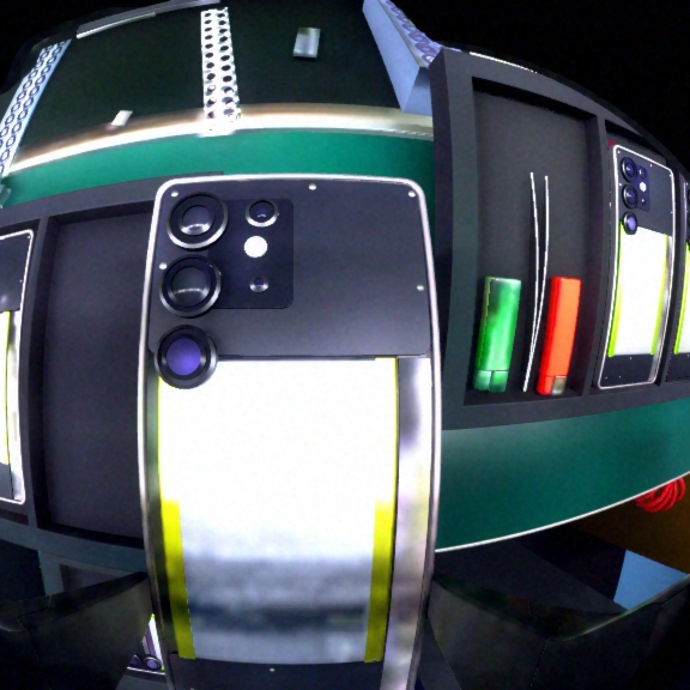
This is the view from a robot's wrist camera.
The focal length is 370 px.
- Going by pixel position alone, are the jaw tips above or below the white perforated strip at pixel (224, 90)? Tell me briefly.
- The jaw tips appear below the white perforated strip at pixel (224, 90) in the photo.
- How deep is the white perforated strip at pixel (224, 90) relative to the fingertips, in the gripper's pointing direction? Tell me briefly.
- Close to 4.5 in.
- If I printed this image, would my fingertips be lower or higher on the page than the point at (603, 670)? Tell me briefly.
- The fingertips are higher in the image.
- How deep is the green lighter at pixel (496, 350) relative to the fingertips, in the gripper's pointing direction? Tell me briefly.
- Close to 3.3 in.
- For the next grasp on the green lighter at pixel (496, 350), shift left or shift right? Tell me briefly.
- From what I can see, right.
